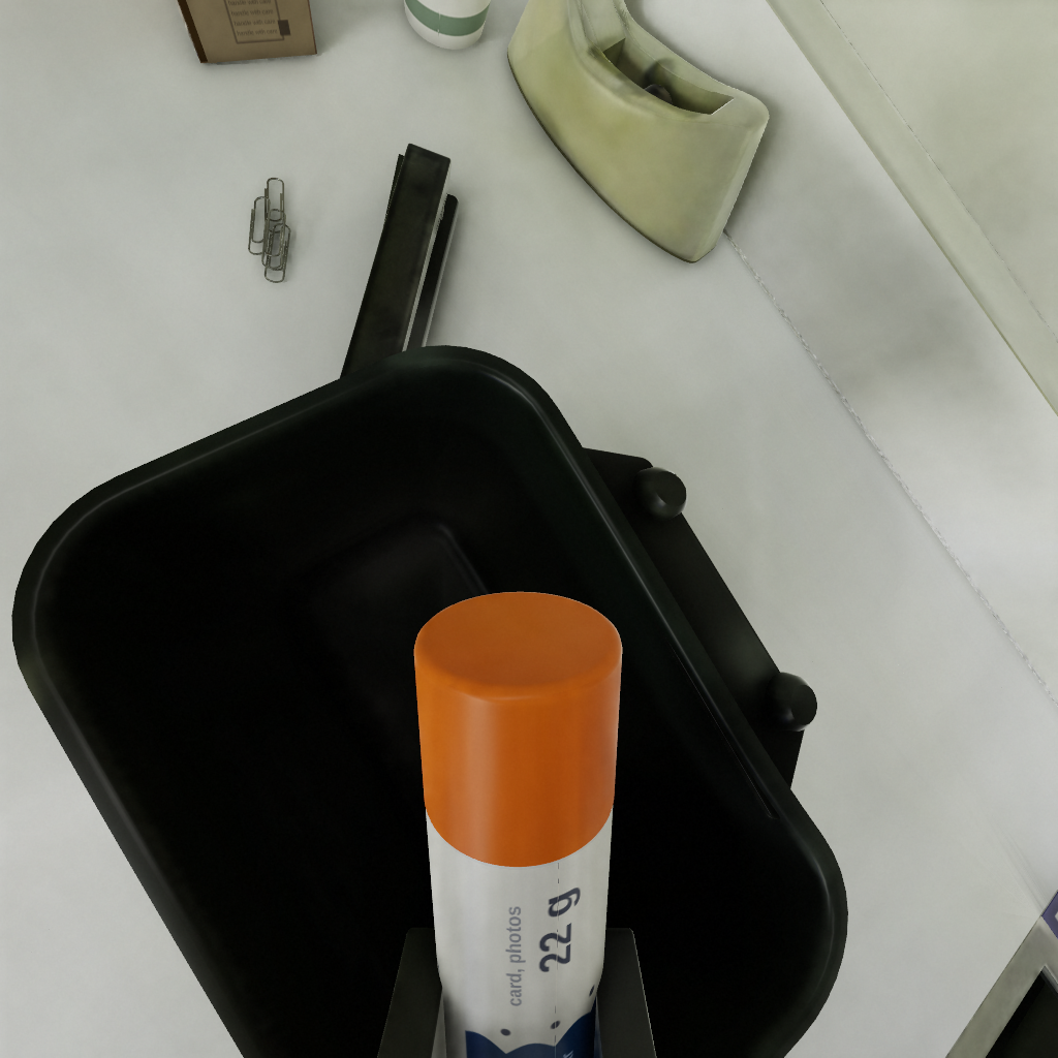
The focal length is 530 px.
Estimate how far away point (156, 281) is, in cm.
27.5
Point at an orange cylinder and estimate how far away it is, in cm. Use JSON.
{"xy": [496, 767], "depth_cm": 5.9}
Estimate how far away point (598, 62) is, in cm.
30.7
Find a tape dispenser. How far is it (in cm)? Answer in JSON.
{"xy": [603, 117], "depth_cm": 31.3}
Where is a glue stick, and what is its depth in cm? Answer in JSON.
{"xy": [505, 954], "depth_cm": 6.8}
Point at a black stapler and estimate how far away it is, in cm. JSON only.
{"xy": [402, 256], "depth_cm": 25.7}
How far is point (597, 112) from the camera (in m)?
0.31
